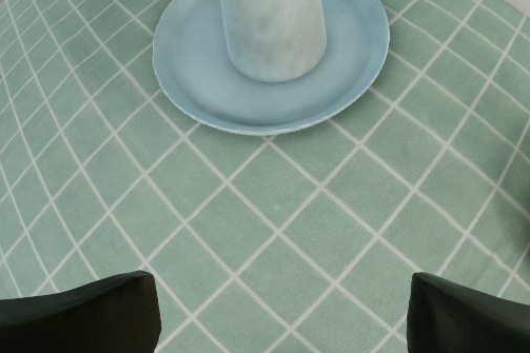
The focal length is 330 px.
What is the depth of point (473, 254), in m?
0.182
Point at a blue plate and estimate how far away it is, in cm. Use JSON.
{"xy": [214, 89], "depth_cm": 23.2}
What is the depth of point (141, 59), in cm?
25.4
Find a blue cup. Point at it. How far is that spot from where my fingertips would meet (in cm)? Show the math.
Where the fingertips would meet: at (279, 306), depth ≈ 8.1 cm
Blue cup: at (276, 40), depth ≈ 19.4 cm
Forward = object depth - fingertip depth = 19.4 - 8.1 = 11.3 cm
Right of the fingertips ≈ -0.7 cm
Down from the fingertips ≈ -10.4 cm
Straight-line distance = sqrt(forward^2 + right^2 + down^2) = sqrt(11.3^2 + (-0.7)^2 + (-10.4)^2) = 15.4 cm
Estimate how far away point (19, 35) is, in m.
0.290
